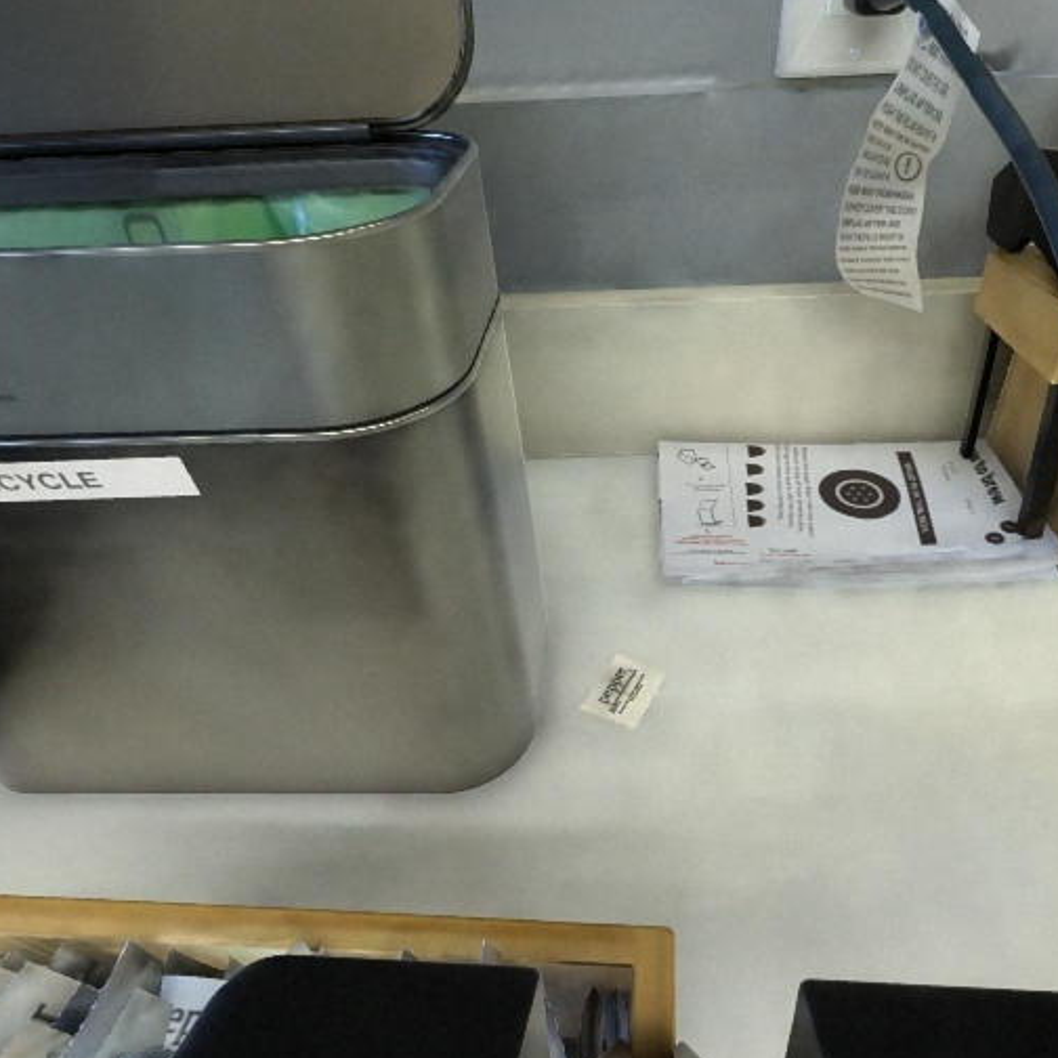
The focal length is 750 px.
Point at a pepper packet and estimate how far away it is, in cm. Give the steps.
Pixel: (626, 685)
Opposite edges: (600, 676), (648, 704)
Span in pixels = √((648 − 600)² + (704 − 676)²) = 56 px
True span ≈ 2.6 cm
Depth = focal length × true span / span in pixels = 750 × 2.6 / 56 = 34.8 cm
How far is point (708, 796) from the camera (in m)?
0.29
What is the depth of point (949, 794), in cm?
29.0
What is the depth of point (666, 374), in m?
0.45
